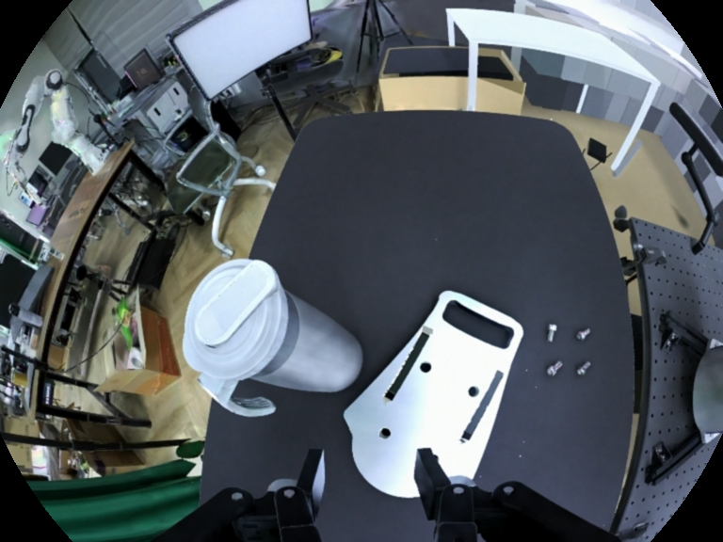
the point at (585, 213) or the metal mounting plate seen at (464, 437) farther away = the point at (585, 213)
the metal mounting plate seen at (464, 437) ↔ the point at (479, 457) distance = 4 centimeters
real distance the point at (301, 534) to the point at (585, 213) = 57 centimeters
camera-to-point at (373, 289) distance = 41 centimeters
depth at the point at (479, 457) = 26 centimeters
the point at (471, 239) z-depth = 41 centimeters
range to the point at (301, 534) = 5 centimeters
